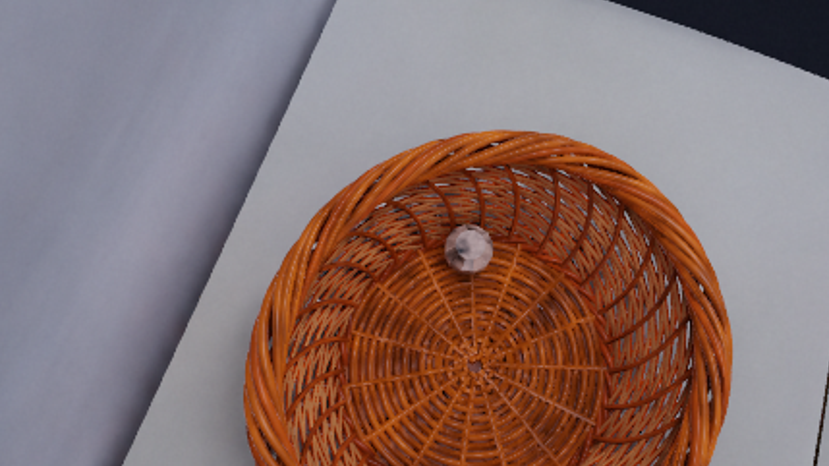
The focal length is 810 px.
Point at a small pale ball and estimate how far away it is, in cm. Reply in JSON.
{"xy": [470, 258], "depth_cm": 52.1}
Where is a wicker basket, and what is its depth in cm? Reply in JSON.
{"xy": [418, 364], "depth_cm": 51.7}
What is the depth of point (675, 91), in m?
0.61
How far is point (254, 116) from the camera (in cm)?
57.6
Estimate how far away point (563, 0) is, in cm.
63.8
